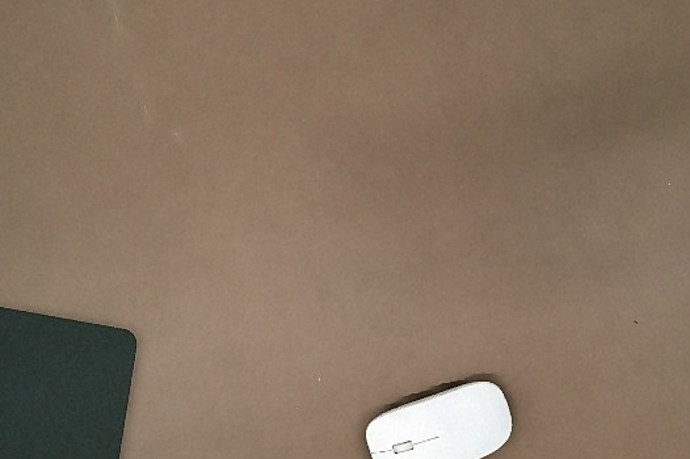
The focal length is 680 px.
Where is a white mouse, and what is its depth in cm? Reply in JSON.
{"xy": [417, 436], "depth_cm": 51.6}
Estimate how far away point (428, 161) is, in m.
0.520
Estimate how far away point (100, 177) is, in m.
0.515
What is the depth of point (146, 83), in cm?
50.9
